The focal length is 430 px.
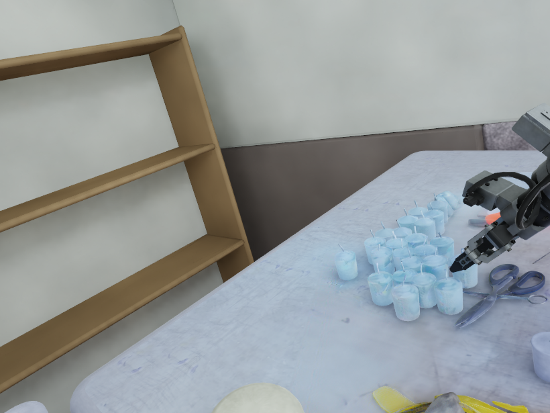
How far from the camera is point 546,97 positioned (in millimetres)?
1092

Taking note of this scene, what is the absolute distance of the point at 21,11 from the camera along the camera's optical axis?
61.31 inches

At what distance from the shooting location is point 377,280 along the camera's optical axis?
646 mm

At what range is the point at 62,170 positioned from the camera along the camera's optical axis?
1.676 meters

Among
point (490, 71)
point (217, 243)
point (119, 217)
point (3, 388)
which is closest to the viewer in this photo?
point (490, 71)

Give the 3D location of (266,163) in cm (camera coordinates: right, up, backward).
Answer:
(-3.8, 19.4, -193.1)

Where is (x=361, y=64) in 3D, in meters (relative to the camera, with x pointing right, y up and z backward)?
(0.290, 0.475, -1.418)

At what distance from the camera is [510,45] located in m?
1.101

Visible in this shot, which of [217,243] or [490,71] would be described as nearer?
[490,71]

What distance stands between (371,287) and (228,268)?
1540 mm

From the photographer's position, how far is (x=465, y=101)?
48.66 inches

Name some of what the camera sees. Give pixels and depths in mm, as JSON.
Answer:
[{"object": "pale lavender-grey candle", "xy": [546, 353], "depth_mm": 449}, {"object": "pale blue candle", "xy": [350, 270], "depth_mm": 736}, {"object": "blue-grey handled scissors", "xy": [485, 302], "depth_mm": 595}]

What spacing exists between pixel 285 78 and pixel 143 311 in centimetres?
118.4

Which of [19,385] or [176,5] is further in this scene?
[176,5]

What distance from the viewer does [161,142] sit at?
77.31 inches

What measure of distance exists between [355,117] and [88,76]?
3.540 ft

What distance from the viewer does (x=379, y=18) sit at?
51.77 inches

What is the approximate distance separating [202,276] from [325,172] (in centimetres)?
86.1
